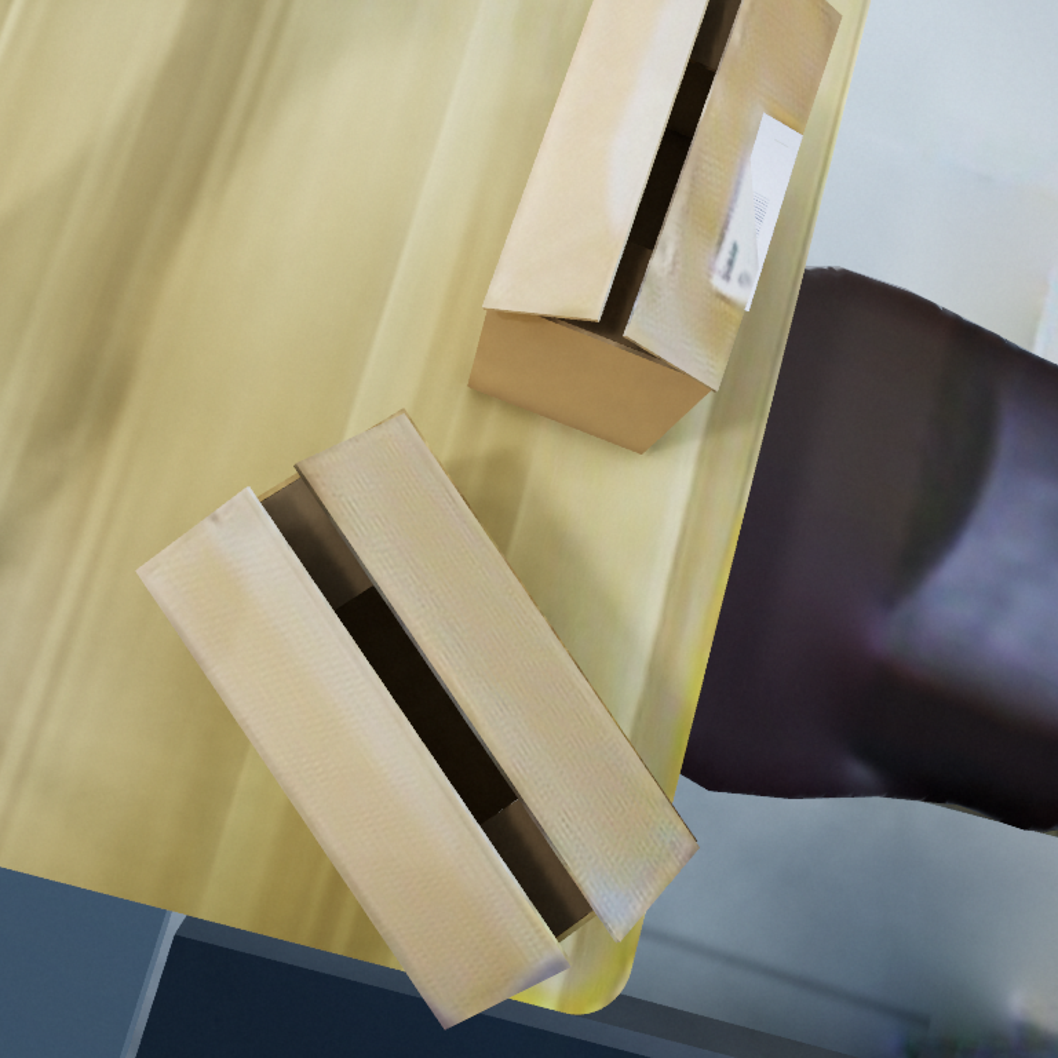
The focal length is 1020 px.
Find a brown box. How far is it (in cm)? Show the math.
Position in the image: (696, 199)
Endpoints: (537, 156), (769, 240)
Size in pixels = sqrt((769 - 537)^2 + (240 - 156)^2) = 247 px
True size: about 9.8 cm
Depth = focal length * true size / size in pixels = 1020 * 9.8 / 247 = 40.5 cm
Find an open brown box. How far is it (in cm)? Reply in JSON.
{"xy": [488, 802], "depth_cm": 48.0}
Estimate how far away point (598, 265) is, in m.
0.374
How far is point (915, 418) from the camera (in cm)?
85.0
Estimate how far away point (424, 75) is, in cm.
52.2
